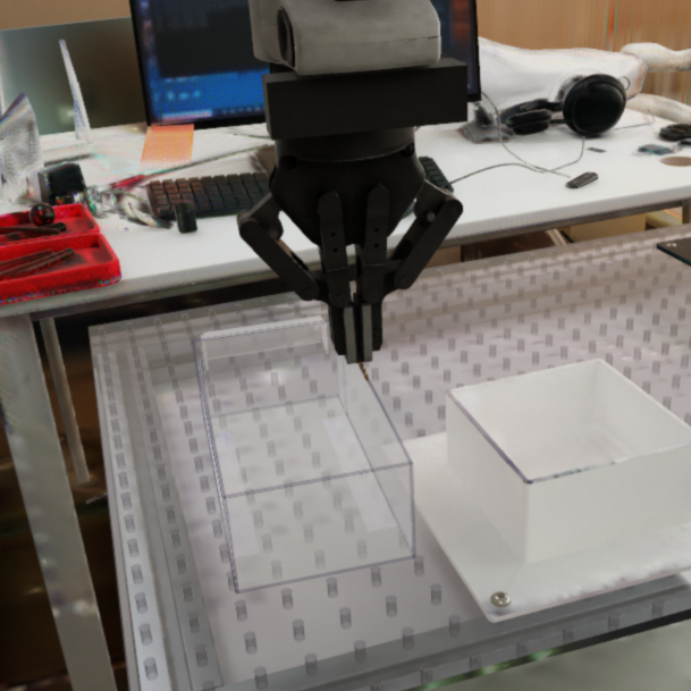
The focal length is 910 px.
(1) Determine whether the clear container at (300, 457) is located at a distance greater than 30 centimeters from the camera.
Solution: Yes
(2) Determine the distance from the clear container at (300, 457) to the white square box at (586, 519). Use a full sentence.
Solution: The segment joining the clear container at (300, 457) and the white square box at (586, 519) has a length of 19.3 centimeters.
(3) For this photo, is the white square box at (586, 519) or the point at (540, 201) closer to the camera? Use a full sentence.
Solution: Between the point at (540, 201) and the white square box at (586, 519), the nearer to the camera turns out to be the white square box at (586, 519).
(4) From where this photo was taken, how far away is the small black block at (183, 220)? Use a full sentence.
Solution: The depth of the small black block at (183, 220) is 121.5 centimeters.
